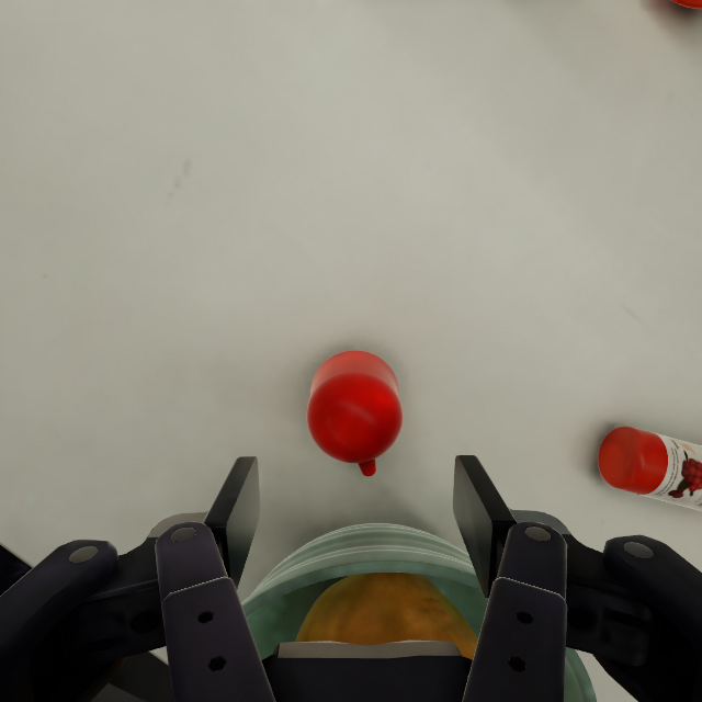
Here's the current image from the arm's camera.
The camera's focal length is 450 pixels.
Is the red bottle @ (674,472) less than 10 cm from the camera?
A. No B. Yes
A.
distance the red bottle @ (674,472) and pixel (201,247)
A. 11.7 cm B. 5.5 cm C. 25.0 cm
C.
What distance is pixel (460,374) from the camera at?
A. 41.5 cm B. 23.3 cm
B.
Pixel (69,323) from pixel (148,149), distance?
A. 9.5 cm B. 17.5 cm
A.
